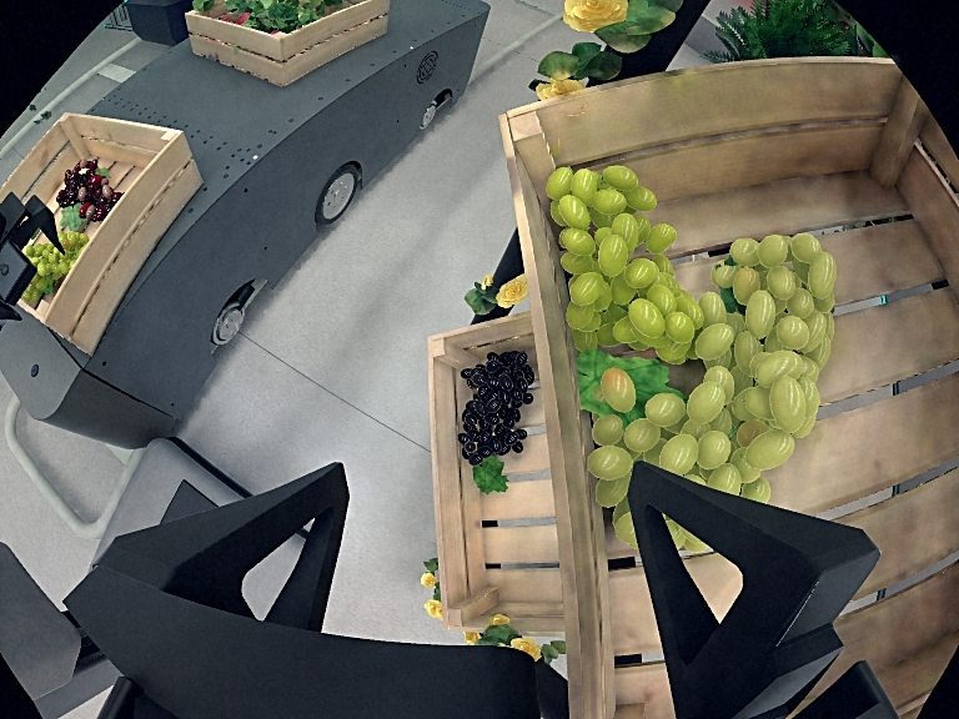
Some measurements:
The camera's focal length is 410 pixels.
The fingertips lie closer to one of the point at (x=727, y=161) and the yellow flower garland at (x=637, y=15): the yellow flower garland at (x=637, y=15).
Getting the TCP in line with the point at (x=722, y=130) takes 18 cm right and 16 cm up.
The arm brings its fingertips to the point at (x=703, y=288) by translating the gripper 17 cm right, 3 cm up and 19 cm forward.
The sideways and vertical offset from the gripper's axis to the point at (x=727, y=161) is 21 cm right and 14 cm up.
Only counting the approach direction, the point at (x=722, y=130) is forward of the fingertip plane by 19 cm.
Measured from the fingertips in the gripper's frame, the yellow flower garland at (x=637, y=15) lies 9 cm right, 20 cm up and 13 cm forward.
